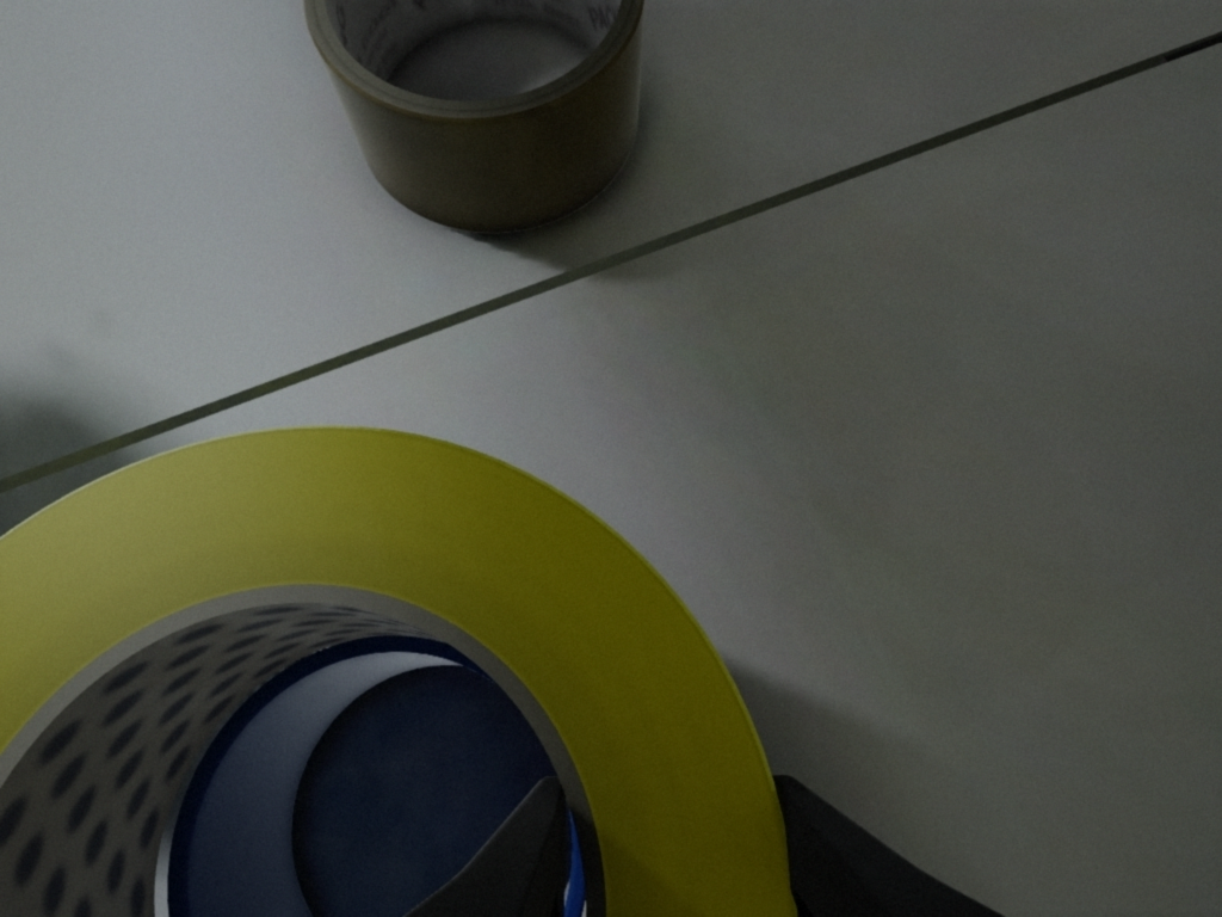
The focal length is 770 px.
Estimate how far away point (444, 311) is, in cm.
22.1
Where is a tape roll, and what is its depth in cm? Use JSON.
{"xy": [512, 174], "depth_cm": 20.5}
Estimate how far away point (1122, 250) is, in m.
0.229
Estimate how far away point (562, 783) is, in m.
0.098
